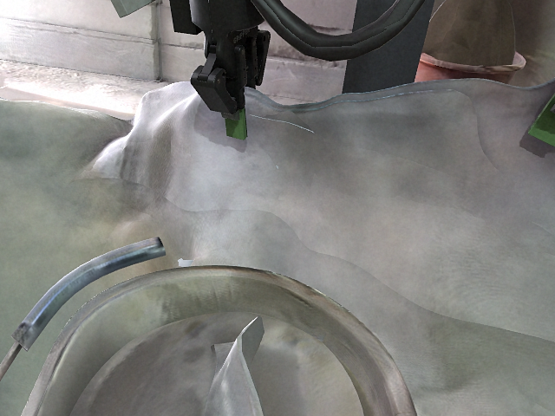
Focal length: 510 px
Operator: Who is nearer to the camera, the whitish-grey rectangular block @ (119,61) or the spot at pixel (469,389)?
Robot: the spot at pixel (469,389)
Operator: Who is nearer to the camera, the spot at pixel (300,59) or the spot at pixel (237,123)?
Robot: the spot at pixel (237,123)
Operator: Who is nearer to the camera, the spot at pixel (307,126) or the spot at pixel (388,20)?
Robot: the spot at pixel (388,20)
